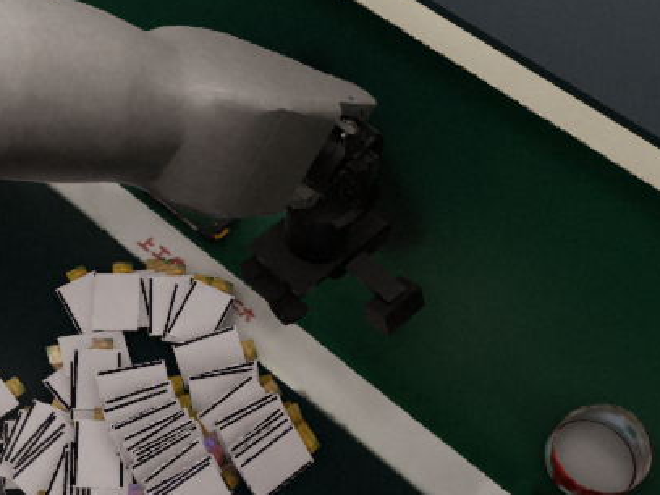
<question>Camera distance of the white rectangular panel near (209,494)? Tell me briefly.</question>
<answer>Estimated at 80.4 cm.</answer>
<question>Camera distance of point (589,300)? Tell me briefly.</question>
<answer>Estimated at 96.5 cm.</answer>
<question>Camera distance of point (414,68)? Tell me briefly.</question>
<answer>Estimated at 111.6 cm.</answer>
